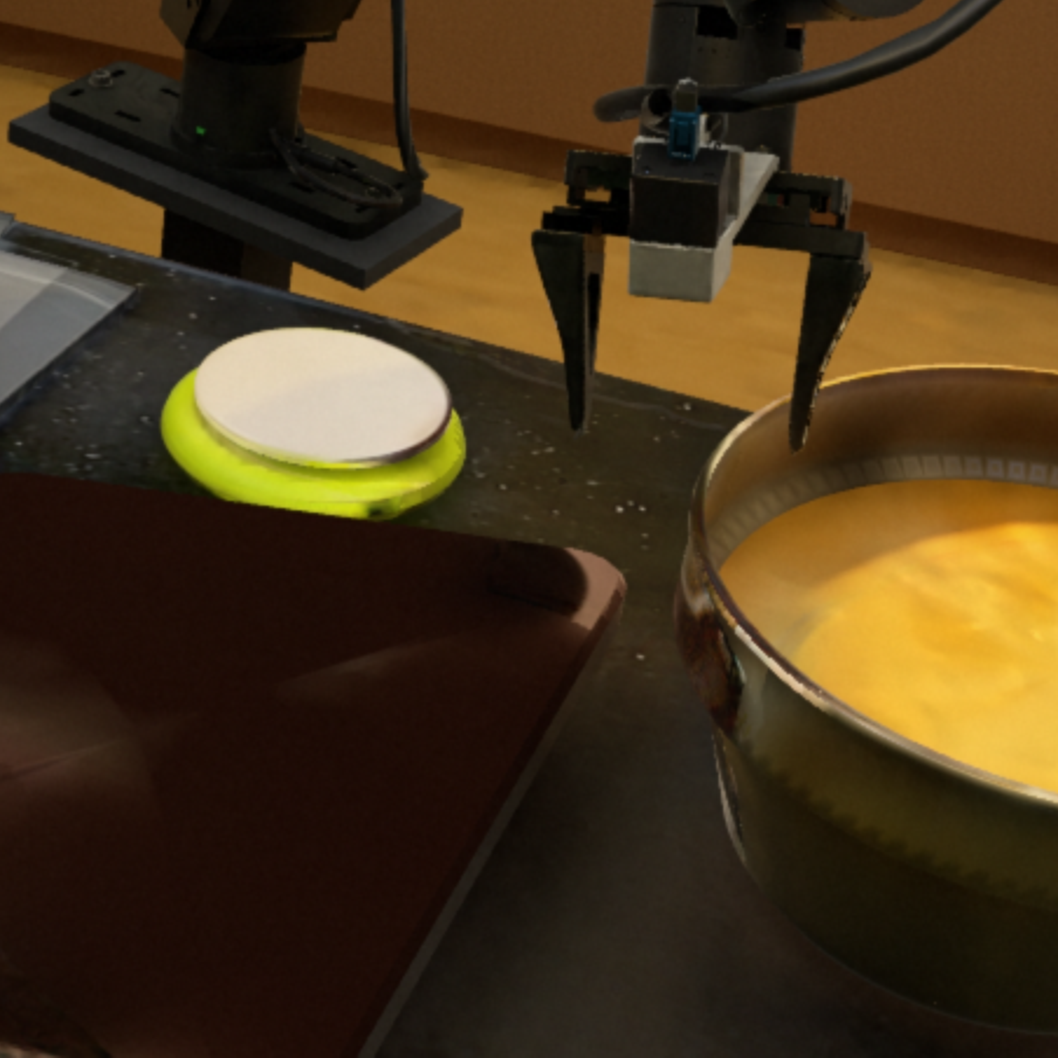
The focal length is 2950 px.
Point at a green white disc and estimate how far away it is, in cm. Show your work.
Position in the image: (256, 396)
Endpoints: (168, 399), (465, 440)
Apparent size = √((465 - 168)² + (440 - 399)²) = 300 px
True size ≈ 13.5 cm
Depth = focal length × true size / apparent size = 2950 × 13.5 / 300 = 132.8 cm
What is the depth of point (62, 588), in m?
1.122
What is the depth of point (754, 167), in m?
1.035
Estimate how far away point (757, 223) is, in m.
1.050
